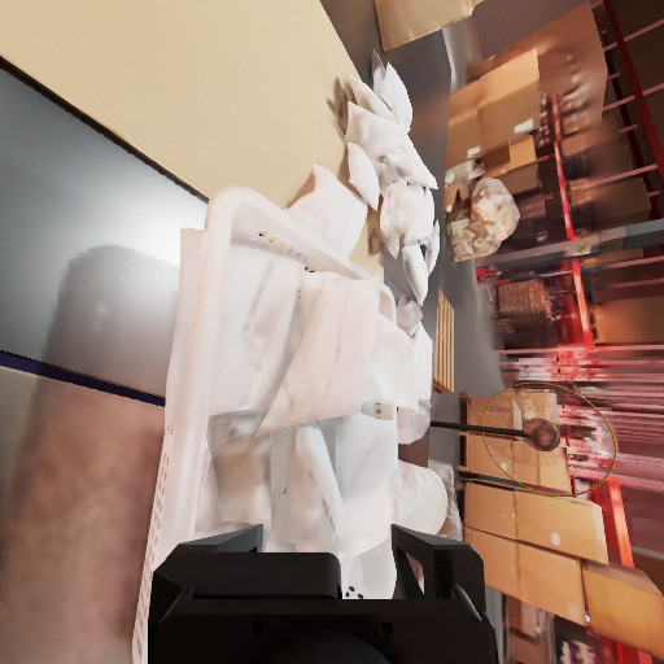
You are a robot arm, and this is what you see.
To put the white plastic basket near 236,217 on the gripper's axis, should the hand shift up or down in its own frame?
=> up
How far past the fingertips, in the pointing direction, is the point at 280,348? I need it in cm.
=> approximately 5.0 centimeters
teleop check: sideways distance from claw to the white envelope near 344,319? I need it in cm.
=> right by 1.5 centimeters
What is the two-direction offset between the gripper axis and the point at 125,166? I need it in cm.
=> left by 18.0 centimeters, up by 28.4 centimeters
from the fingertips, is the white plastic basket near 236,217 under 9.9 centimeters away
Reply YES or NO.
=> NO
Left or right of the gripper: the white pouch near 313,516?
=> left
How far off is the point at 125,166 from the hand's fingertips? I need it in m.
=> approximately 0.338 meters
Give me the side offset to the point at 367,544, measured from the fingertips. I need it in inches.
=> right by 1.6 inches
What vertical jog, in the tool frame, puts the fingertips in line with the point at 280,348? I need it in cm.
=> up by 12.5 centimeters
